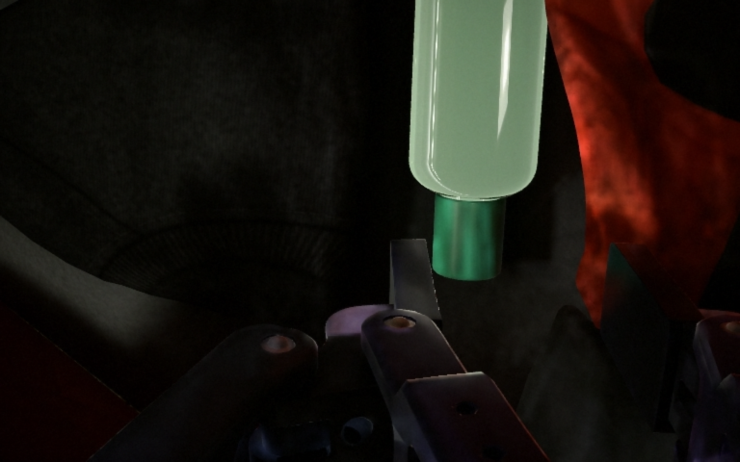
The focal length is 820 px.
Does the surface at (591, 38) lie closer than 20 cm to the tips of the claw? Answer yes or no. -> Yes.
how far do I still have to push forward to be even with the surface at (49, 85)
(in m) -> 0.112 m.
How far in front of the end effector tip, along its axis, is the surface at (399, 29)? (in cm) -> 11.6 cm.
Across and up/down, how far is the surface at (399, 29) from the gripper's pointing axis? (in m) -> 0.019 m left, then 0.038 m up.
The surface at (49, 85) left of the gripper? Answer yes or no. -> Yes.
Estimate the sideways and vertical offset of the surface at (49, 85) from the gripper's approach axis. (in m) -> 0.134 m left, then 0.021 m up.
